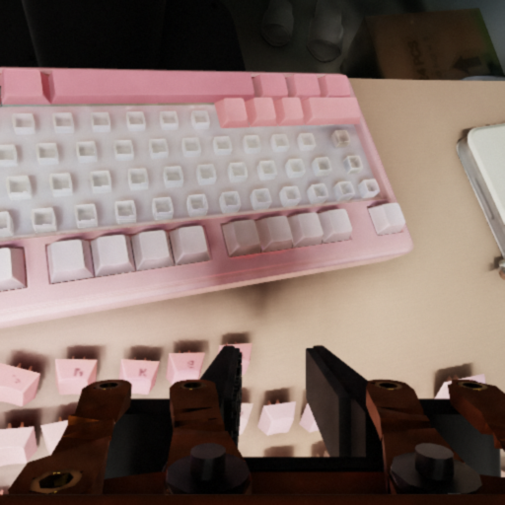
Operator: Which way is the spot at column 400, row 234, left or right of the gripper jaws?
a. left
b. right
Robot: b
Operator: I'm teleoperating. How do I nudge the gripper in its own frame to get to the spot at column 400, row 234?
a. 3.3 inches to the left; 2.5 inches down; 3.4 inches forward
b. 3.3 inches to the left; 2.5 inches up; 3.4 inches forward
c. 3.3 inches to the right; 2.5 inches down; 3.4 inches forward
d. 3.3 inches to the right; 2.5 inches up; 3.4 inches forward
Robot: d
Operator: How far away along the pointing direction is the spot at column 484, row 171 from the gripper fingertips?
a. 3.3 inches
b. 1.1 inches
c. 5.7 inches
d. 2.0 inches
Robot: c
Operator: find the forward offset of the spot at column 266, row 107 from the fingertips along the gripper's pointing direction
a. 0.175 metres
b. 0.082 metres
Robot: b
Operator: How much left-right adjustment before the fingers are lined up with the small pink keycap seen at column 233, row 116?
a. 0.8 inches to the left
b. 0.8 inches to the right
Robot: a
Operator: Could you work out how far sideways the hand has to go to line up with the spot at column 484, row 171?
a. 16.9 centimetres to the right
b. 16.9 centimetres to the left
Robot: a
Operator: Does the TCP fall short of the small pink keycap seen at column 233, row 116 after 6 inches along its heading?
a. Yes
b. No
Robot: b
